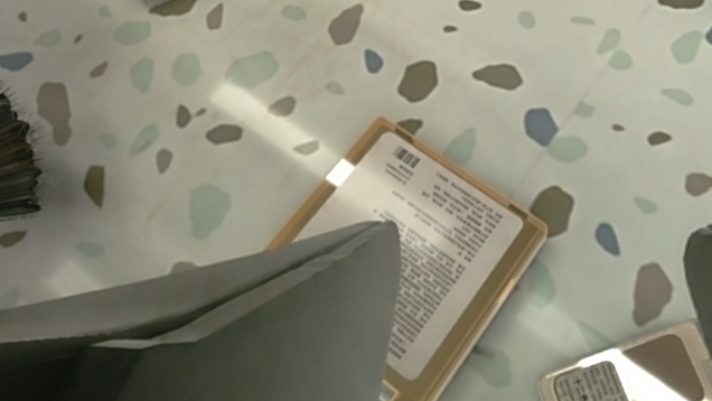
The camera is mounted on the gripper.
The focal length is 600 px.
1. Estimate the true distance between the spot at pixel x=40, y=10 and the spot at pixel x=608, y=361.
26.3 centimeters
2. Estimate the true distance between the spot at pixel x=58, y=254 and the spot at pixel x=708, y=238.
21.6 centimeters
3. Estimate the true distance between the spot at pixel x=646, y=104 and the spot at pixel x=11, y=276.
22.8 centimeters
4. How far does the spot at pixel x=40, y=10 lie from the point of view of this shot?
28.2 centimeters
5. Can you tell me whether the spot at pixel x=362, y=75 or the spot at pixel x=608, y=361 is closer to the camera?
the spot at pixel x=608, y=361
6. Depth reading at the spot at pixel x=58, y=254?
24.0 centimeters
